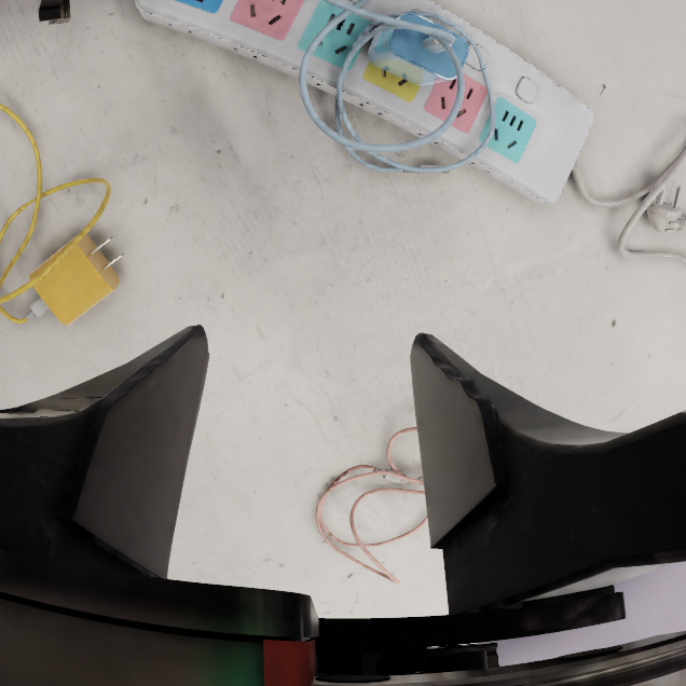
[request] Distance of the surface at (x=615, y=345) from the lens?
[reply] 43.2 centimetres
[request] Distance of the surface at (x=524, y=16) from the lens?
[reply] 29.6 centimetres
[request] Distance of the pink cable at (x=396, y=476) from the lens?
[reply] 40.7 centimetres
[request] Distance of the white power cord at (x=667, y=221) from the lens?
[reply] 36.0 centimetres
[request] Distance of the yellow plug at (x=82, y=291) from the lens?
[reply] 28.5 centimetres
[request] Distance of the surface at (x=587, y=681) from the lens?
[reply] 3.0 centimetres
